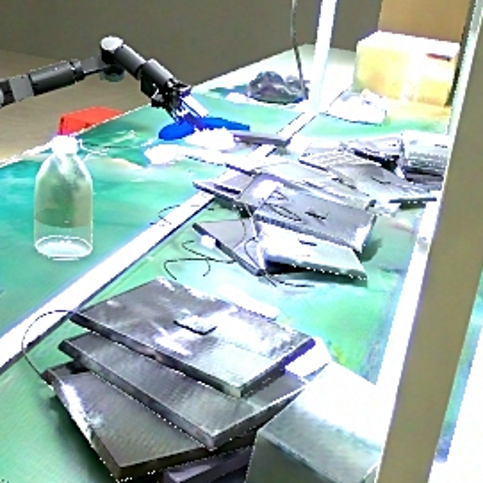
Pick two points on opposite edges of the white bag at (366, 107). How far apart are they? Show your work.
Physical span ≈ 16.0 cm
Edge pixels: (338, 99), (386, 114)
Span in pixels = √((386 - 338)² + (114 - 99)²) = 50 px
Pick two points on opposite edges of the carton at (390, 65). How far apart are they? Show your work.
Physical span ≈ 37.2 cm
Edge pixels: (354, 59), (454, 76)
Span in pixels = √((454 - 354)² + (76 - 59)²) = 101 px
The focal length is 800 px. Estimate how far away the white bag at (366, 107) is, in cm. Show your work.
Distance = focal length · physical span / span in pixels = 800 · 16.0 / 50 = 256.0 cm
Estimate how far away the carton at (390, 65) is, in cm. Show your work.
Distance = focal length · physical span / span in pixels = 800 · 37.2 / 101 = 294.7 cm
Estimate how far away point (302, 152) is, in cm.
203.9
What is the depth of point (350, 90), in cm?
310.6
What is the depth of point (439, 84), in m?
2.966
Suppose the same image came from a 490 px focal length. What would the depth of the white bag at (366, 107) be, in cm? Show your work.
Distance = focal length · physical span / span in pixels = 490 · 16.0 / 50 = 156.8 cm
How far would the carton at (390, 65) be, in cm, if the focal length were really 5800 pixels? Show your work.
Distance = focal length · physical span / span in pixels = 5800 · 37.2 / 101 = 2136.2 cm
